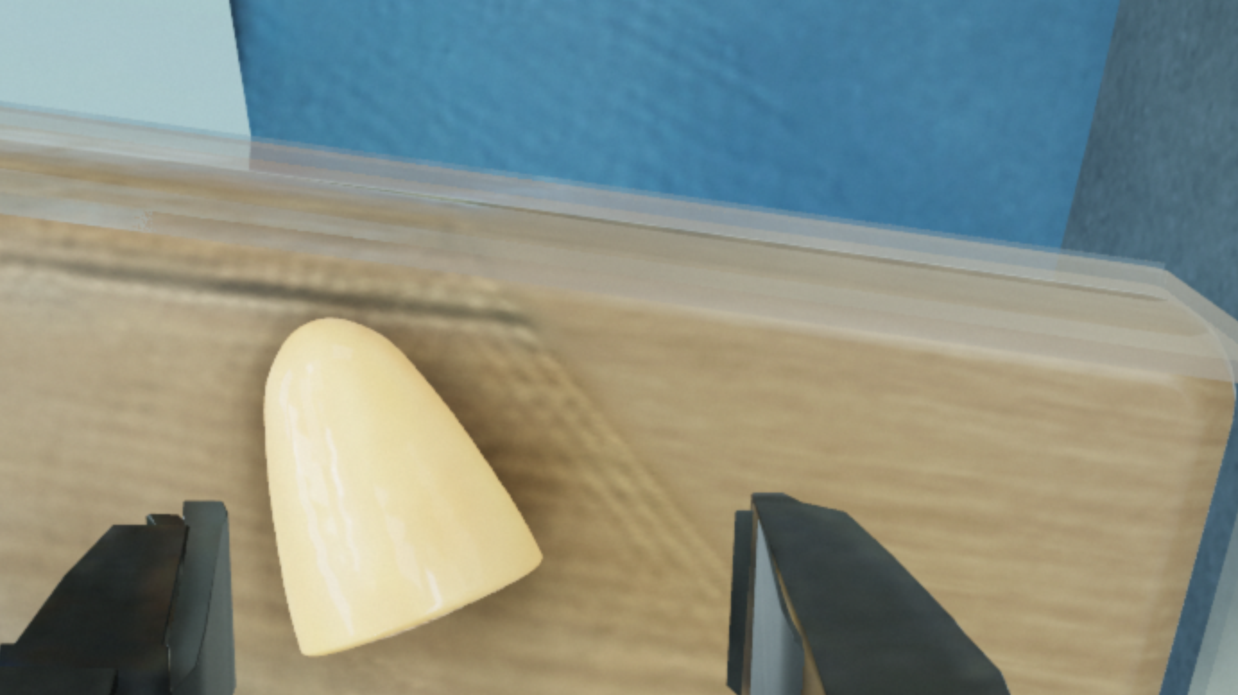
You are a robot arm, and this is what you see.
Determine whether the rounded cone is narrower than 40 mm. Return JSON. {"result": true}
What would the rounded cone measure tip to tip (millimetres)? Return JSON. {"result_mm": 45}
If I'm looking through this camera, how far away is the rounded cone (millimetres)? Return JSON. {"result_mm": 252}
